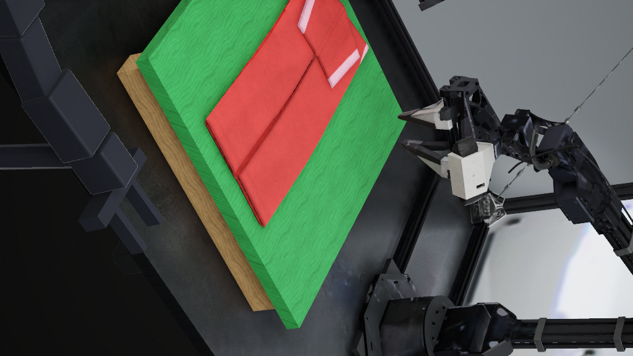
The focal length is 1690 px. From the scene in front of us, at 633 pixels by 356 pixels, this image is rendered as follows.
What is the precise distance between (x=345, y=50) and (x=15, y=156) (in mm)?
850

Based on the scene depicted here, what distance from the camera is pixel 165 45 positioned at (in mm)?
2022

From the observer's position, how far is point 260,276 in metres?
2.154

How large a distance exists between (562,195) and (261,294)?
0.410m

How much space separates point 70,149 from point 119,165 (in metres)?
0.049

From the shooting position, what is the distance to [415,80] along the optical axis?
106.82 inches

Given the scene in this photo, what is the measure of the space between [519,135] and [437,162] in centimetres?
13.0

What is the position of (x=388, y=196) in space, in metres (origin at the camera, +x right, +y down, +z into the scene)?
(0.110, 0.029, 2.587)

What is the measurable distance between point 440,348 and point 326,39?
0.476 metres

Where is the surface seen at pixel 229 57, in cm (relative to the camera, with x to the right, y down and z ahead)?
(-11.1, -15.2, 213.5)

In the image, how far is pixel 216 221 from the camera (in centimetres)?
214.9

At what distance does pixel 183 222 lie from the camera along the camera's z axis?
212.5 cm

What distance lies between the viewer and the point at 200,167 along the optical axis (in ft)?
6.791

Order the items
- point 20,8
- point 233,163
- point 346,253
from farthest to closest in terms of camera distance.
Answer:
1. point 346,253
2. point 233,163
3. point 20,8

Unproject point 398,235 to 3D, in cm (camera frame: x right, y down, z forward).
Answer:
(12.6, 8.8, 259.7)

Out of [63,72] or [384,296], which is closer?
[63,72]

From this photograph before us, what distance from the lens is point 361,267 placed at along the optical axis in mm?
2489

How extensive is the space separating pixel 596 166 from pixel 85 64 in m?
0.658

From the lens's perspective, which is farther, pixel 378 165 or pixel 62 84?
pixel 378 165

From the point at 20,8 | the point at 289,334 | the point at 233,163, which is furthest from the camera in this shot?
the point at 289,334

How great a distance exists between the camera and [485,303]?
245.8 centimetres

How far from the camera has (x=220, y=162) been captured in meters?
2.088

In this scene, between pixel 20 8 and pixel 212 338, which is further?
pixel 212 338
